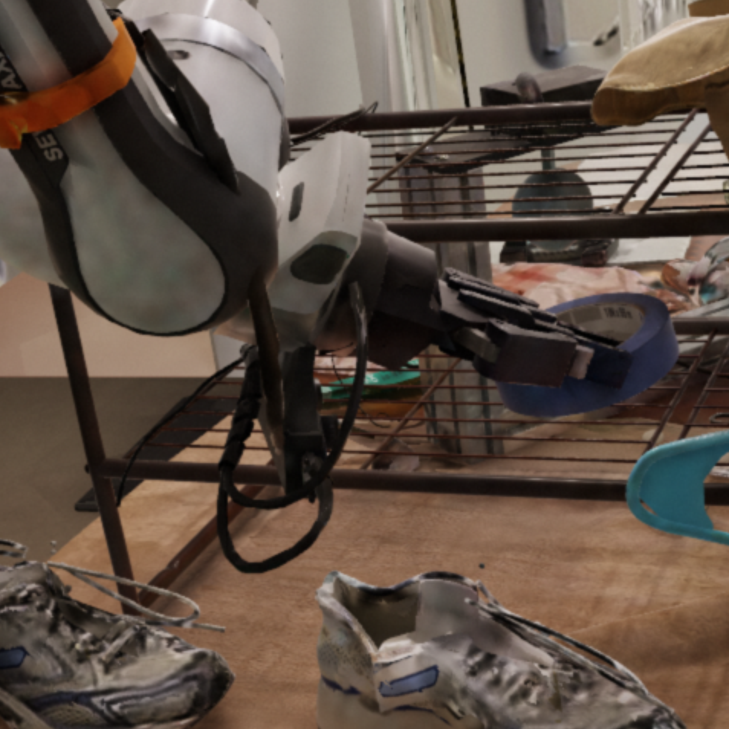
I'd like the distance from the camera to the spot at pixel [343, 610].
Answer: About 100.9 cm
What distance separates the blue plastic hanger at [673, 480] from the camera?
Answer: About 84.7 cm
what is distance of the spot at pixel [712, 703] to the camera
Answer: About 103.6 cm
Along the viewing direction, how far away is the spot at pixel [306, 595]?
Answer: About 125.1 cm
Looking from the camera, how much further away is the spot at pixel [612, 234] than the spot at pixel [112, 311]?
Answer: About 24.3 cm
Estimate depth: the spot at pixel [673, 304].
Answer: About 159.3 cm
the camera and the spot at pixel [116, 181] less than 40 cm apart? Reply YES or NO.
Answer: NO
